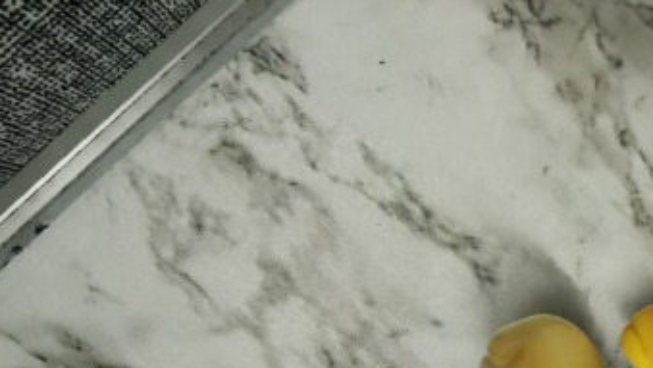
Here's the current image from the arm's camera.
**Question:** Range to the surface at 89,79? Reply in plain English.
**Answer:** Depth: 35.9 centimeters.

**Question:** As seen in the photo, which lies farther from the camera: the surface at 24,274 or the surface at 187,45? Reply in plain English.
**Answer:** It's the surface at 187,45.

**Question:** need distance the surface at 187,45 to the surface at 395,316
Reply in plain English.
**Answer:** They're about 21.6 centimeters apart.

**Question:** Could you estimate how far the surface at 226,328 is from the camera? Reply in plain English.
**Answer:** Somewhere near 27.2 centimeters.

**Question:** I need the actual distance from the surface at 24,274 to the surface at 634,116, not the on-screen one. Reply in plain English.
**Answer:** It's about 32.2 centimeters.

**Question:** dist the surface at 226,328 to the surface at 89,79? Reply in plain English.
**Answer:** 17.7 centimeters

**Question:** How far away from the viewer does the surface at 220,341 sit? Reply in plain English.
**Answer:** The camera is 27.2 centimeters from the surface at 220,341.

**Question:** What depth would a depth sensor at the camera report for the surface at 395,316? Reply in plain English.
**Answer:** Around 24.9 centimeters.

